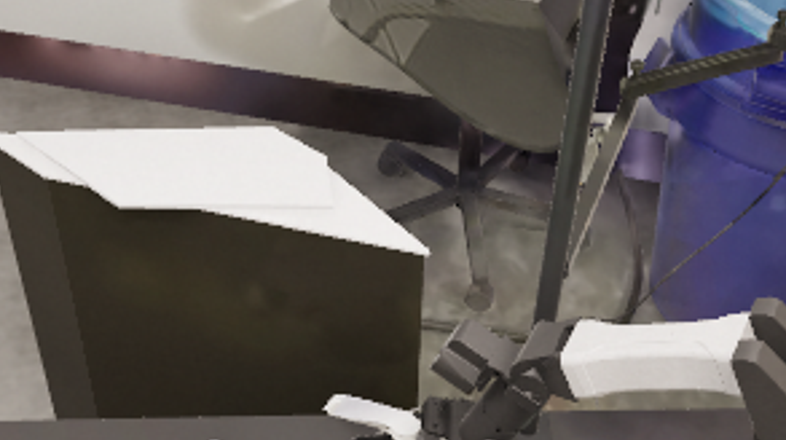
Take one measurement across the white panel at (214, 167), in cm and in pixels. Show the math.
Physical size ≈ 41.9 cm
Opposite edges: (61, 167), (327, 167)
Size in pixels = 327 - 61 = 266 px
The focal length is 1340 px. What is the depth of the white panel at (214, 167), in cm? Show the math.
Distance = focal length · physical size / size in pixels = 1340 · 41.9 / 266 = 211.1 cm
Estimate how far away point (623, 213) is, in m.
3.246
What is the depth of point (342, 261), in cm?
208.3
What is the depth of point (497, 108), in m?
2.722
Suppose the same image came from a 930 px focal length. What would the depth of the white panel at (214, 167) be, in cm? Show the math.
Distance = focal length · physical size / size in pixels = 930 · 41.9 / 266 = 146.5 cm
